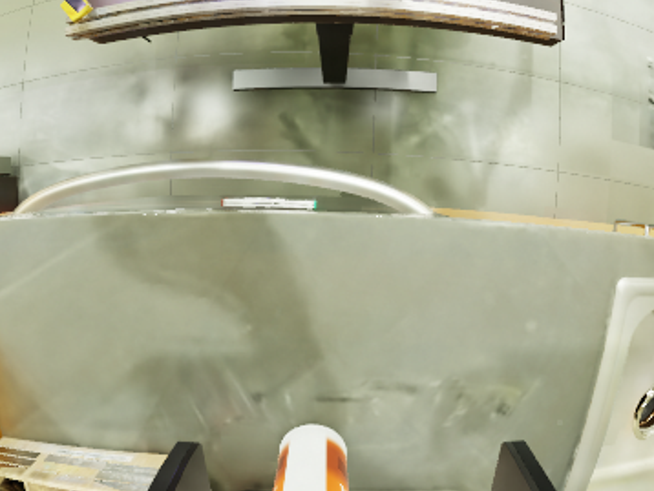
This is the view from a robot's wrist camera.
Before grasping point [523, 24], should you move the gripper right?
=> Yes
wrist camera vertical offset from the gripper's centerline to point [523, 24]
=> Up by 252 millimeters
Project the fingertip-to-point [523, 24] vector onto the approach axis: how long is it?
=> 304 millimeters
